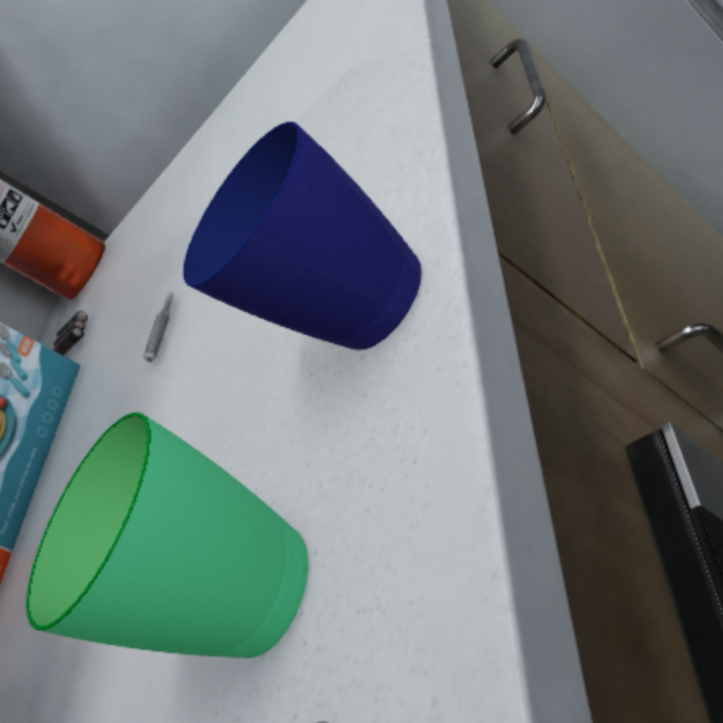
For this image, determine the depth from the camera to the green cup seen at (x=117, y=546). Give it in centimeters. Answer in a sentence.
The distance from the camera to the green cup seen at (x=117, y=546) is 22.8 centimetres.
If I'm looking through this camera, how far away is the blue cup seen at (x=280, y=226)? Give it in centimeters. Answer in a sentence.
The estimated depth of the blue cup seen at (x=280, y=226) from the camera is 27.0 centimetres.
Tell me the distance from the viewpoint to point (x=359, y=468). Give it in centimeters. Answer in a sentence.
Seen from the camera, point (x=359, y=468) lies at a depth of 29.3 centimetres.
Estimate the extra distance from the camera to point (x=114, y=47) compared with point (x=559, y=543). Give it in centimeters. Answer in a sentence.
The depth of point (x=114, y=47) minus the depth of point (x=559, y=543) comes out to 55.3 centimetres.
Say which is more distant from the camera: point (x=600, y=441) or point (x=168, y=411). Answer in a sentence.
For point (x=600, y=441) versus point (x=168, y=411), the deeper object is point (x=168, y=411).
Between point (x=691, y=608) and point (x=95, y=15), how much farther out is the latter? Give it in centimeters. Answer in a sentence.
The camera's distance to point (x=95, y=15) is greater than its distance to point (x=691, y=608) by 49.4 centimetres.
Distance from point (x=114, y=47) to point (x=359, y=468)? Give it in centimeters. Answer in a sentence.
Point (x=359, y=468) and point (x=114, y=47) are 73.6 centimetres apart.
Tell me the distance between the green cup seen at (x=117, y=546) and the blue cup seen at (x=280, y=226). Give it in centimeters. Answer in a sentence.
Going straight from the green cup seen at (x=117, y=546) to the blue cup seen at (x=280, y=226) covers 12.1 centimetres.
